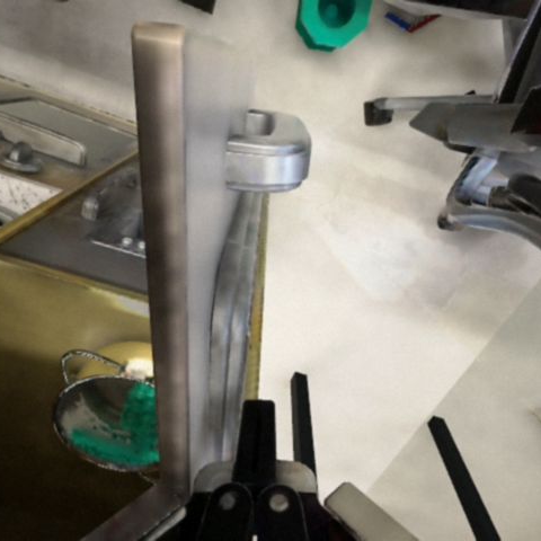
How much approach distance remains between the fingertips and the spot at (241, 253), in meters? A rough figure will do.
approx. 0.03 meters
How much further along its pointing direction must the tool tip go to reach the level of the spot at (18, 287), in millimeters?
approx. 218 millimeters
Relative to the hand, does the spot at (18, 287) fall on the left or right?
left
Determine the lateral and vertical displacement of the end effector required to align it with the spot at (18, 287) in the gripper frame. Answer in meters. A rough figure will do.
0.23 meters to the left, 0.04 meters down
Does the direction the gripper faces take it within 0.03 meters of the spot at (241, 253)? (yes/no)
no
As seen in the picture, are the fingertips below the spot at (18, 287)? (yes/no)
yes
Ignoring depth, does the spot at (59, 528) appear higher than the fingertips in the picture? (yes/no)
no
